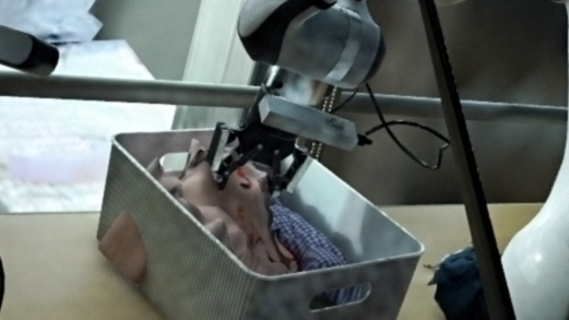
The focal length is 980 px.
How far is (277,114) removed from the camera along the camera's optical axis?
1223 millimetres

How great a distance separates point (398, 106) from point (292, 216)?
0.412 m

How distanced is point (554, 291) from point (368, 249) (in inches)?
27.84

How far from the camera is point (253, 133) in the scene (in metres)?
1.326

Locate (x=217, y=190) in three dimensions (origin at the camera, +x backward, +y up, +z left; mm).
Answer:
(-1349, -41, 90)

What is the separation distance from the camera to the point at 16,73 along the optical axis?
1.436m

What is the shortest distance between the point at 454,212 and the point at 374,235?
497 millimetres

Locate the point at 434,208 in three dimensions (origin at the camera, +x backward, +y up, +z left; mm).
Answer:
(-1832, -90, -280)

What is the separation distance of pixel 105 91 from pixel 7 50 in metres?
0.685

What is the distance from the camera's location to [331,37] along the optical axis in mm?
1163

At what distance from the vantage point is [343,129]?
127.2 centimetres

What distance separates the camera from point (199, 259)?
4.003ft

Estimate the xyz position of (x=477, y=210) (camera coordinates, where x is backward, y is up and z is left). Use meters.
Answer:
(-0.651, -0.034, -0.129)

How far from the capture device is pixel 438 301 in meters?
1.461

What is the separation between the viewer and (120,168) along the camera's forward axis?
4.464ft

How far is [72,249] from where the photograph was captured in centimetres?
139.3

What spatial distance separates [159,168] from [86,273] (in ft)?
0.563
